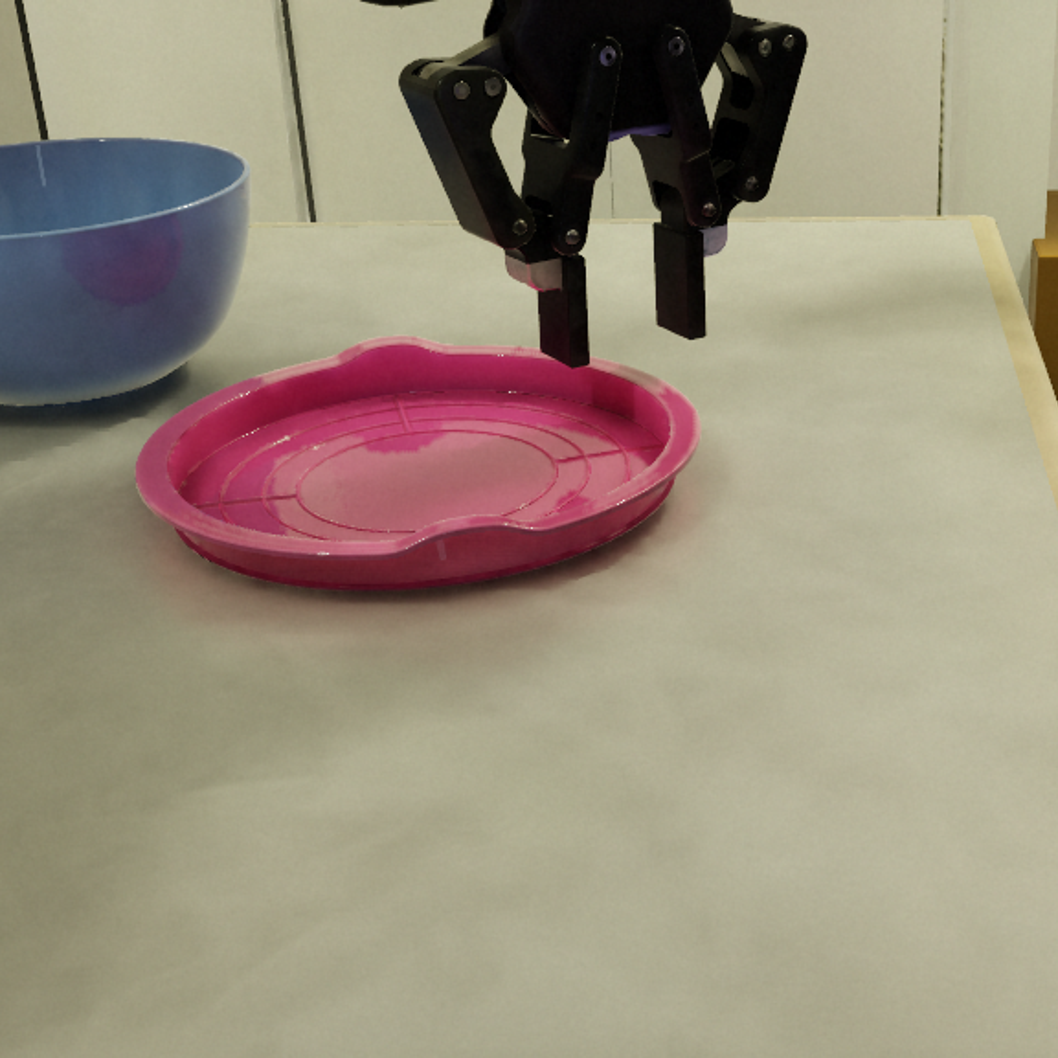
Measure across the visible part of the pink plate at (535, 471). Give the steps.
Physical size: about 17.1 cm
Edges: (135, 462), (688, 462)
Apparent size = 688 - 135 = 553 px
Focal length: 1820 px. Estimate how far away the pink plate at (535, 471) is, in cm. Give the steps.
Distance = focal length * physical size / apparent size = 1820 * 17.1 / 553 = 56.3 cm
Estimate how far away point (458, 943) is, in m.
0.368
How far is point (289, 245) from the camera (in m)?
0.848
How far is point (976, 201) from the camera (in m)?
2.184
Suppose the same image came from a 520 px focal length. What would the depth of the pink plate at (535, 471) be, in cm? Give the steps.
Distance = focal length * physical size / apparent size = 520 * 17.1 / 553 = 16.1 cm
